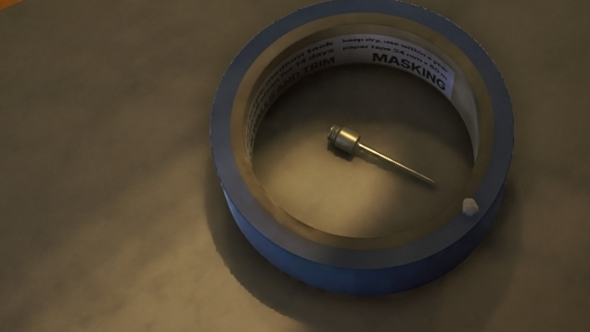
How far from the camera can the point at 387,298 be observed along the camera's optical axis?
13.36 inches

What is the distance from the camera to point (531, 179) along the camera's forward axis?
356mm

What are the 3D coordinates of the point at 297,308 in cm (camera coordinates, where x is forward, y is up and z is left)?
(33.8, -4.4, -0.1)

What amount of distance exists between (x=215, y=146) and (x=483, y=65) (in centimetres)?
8.8

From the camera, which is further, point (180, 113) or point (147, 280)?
point (180, 113)

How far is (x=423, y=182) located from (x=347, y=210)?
0.088 feet

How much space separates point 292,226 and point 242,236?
0.032m

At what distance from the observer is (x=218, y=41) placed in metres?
0.381

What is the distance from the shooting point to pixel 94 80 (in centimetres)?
37.5

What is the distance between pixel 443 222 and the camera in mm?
322

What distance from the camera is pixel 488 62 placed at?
13.57 inches

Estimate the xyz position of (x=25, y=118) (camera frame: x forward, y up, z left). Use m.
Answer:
(0.369, 0.016, 0.092)

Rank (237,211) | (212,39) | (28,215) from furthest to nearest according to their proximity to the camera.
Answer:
(212,39), (28,215), (237,211)

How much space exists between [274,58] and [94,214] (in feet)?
0.254

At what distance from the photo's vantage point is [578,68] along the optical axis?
14.72 inches

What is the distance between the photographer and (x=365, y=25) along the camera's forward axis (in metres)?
0.353

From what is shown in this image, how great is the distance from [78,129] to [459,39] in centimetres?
13.0

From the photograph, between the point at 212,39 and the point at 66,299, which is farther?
the point at 212,39

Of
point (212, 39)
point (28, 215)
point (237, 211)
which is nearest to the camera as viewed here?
point (237, 211)

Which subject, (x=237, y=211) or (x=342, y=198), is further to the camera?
(x=342, y=198)

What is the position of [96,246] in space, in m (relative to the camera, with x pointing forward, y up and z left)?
(0.349, -0.026, 0.064)

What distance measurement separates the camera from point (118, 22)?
0.385 meters

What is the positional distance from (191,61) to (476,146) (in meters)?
0.102
